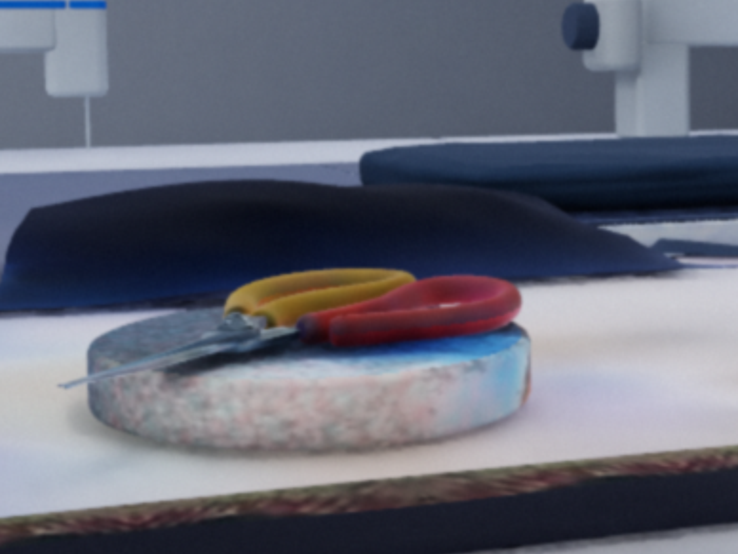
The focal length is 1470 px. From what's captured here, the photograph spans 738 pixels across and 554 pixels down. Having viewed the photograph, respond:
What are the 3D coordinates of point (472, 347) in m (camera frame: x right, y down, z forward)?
(0.034, 0.023, 0.488)

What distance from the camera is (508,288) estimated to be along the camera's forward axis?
1.774ft

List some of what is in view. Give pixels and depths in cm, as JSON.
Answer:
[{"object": "scissors", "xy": [328, 303], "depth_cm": 53.9}]

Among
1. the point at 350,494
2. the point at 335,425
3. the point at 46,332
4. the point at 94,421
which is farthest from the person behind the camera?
the point at 46,332

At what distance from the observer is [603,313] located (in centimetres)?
68.2

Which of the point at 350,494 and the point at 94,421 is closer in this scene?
the point at 350,494

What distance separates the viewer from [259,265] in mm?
747

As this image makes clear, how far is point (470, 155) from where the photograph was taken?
119.1 cm

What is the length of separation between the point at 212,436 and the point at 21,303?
291mm

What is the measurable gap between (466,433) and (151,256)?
344 mm

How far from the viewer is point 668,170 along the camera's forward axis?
110.4cm

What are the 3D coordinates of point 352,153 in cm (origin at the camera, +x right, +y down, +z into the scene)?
(-2.1, -16.6, 197.3)

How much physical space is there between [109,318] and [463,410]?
0.277 meters

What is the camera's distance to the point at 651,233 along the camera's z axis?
1080 mm

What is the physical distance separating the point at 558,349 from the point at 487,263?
0.577 feet

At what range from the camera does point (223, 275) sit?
0.736m

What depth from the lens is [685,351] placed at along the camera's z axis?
0.589 metres

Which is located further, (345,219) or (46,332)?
(345,219)
